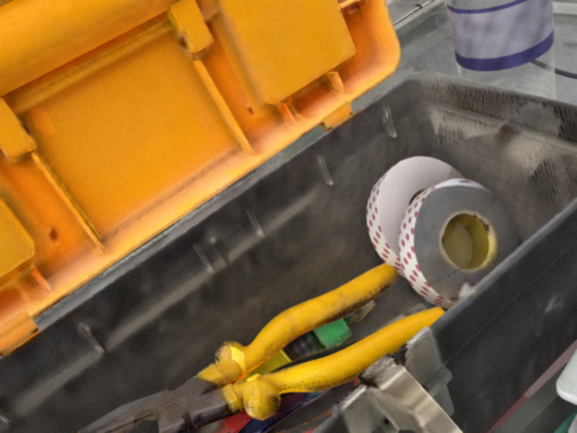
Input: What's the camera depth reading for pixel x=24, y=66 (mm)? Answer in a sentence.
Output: In this image, the depth of pixel x=24, y=66 is roughly 258 mm.
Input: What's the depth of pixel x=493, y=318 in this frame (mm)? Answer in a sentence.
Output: The camera sees pixel x=493, y=318 at a depth of 229 mm.
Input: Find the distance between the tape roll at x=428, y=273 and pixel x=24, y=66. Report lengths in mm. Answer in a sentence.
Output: The direct distance between the tape roll at x=428, y=273 and pixel x=24, y=66 works out to 234 mm.
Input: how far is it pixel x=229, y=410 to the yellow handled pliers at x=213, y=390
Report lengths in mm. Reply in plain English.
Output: Straight-line distance, pixel x=229, y=410 to the yellow handled pliers at x=213, y=390: 14 mm.
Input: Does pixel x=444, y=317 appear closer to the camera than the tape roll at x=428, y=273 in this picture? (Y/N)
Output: Y.
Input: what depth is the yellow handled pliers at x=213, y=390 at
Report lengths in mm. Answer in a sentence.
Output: The distance from the camera to the yellow handled pliers at x=213, y=390 is 282 mm.
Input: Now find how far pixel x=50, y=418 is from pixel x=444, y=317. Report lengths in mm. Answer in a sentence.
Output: Between pixel x=444, y=317 and pixel x=50, y=418, the distance is 208 mm.
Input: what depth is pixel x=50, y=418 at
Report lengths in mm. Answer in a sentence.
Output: In camera coordinates, pixel x=50, y=418 has a depth of 285 mm.
